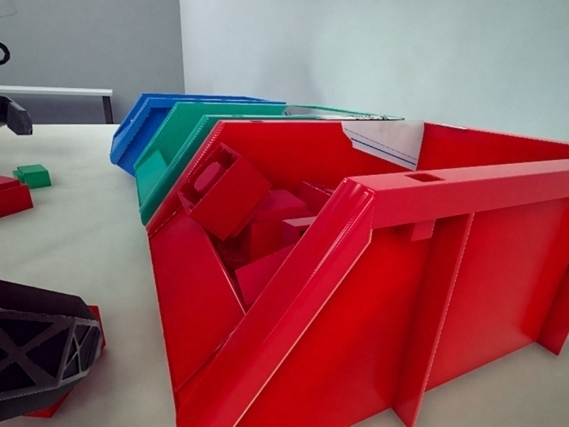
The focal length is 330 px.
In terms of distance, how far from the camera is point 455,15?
0.63 meters

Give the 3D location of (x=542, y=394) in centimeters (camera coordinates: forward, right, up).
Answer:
(11.9, 9.4, -6.5)

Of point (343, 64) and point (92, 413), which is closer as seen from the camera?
point (92, 413)

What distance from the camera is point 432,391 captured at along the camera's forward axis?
11.7 centimetres

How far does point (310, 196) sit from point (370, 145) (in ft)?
0.17

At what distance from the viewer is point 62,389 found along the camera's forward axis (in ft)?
0.30

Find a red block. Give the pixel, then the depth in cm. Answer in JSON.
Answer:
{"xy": [218, 209], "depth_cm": 12.9}

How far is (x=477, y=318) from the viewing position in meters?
0.11

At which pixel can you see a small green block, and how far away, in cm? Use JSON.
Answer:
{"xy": [32, 179], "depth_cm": 29.6}

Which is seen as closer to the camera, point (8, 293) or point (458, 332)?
point (8, 293)

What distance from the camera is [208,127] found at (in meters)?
0.17

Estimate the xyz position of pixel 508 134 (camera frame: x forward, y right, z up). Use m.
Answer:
(0.161, 0.111, 0.039)

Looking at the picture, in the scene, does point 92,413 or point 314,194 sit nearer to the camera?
point 92,413

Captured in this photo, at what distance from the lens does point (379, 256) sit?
0.265 ft

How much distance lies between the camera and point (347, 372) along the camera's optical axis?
0.09 meters

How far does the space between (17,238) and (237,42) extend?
1.81m

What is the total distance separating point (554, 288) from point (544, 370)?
33 millimetres

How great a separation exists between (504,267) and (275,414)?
0.09 metres

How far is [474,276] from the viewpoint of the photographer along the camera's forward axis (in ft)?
0.34
